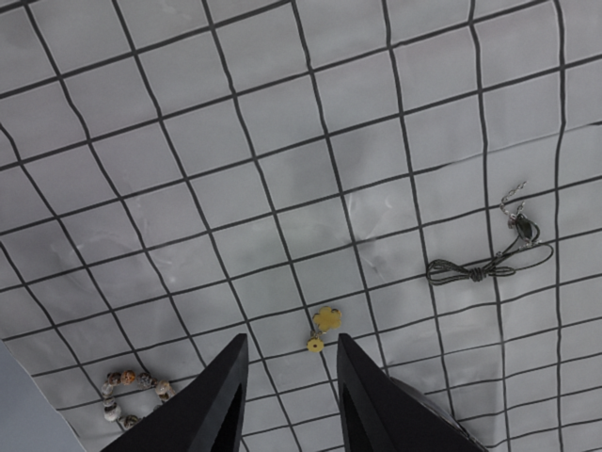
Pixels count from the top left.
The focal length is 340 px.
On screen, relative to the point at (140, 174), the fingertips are lower.
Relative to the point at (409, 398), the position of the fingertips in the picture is higher.
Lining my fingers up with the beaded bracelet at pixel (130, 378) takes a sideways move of 129 mm to the left.
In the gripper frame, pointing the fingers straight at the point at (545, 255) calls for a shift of 181 mm to the right and 33 mm down.
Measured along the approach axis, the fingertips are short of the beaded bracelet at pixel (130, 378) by 110 mm.
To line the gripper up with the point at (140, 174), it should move 97 mm to the left and 28 mm up.
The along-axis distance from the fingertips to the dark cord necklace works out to 124 mm.
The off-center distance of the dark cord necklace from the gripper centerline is 151 mm to the right.
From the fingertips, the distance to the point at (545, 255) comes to 222 mm.
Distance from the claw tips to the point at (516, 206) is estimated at 197 mm.
